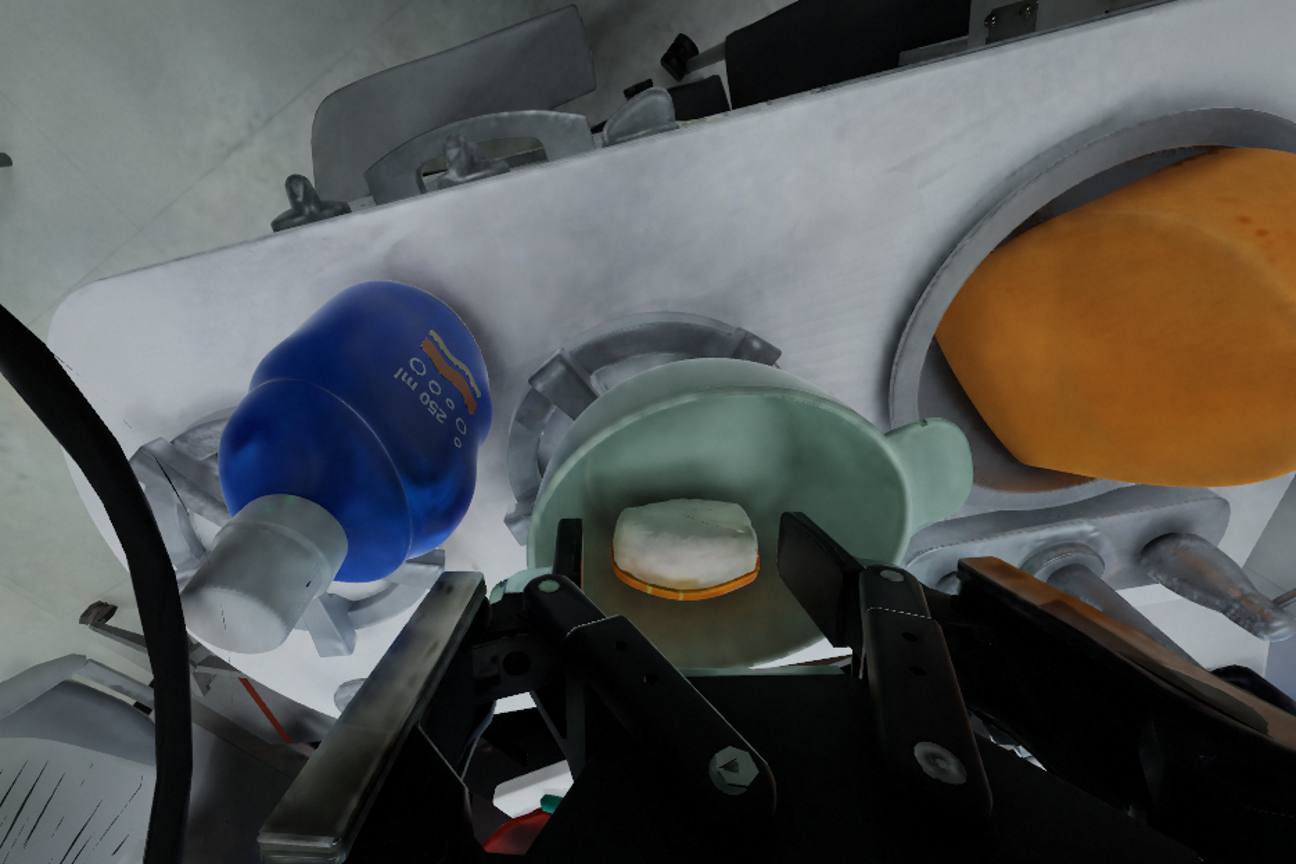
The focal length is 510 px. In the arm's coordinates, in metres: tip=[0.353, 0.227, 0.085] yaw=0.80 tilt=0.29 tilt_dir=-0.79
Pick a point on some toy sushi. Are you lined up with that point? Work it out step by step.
Toy sushi: at (724, 558)
Where the gripper would land: (658, 465)
Error right in the image ≈ 0.020 m
Error up in the image ≈ -0.020 m
Image right, in the arm's axes = (cos(yaw), sin(yaw)) = (cos(0.80), sin(0.80)) = (0.697, 0.717)
Image up, in the arm's axes = (-sin(yaw), cos(yaw)) = (-0.717, 0.697)
Move = error right * image right + error up * image up = 0.020 * (0.697, 0.717) + (-0.020) * (-0.717, 0.697) = (0.028, 0.000) m
Goal = tip + move = (0.353, 0.227) + (0.028, 0.000) = (0.381, 0.227) m
Distance to move = sqrt(0.028^2 + 0.000^2) = 0.028 m
Lined up (within 0.02 m)? 0.028 >= 0.02, so no
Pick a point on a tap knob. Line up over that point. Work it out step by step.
Tap knob: at (1230, 585)
Where the gripper would land: (658, 465)
Error right in the image ≈ 0.252 m
Error up in the image ≈ -0.064 m
Image right, in the arm's axes = (cos(yaw), sin(yaw)) = (cos(0.80), sin(0.80)) = (0.697, 0.717)
Image up, in the arm's axes = (-sin(yaw), cos(yaw)) = (-0.717, 0.697)
Move = error right * image right + error up * image up = 0.252 * (0.697, 0.717) + (-0.064) * (-0.717, 0.697) = (0.222, 0.136) m
Goal = tip + move = (0.353, 0.227) + (0.222, 0.136) = (0.575, 0.363) m
Distance to move = sqrt(0.222^2 + 0.136^2) = 0.260 m
Lined up before the move (within 0.02 m)? 0.260 >= 0.02, so no
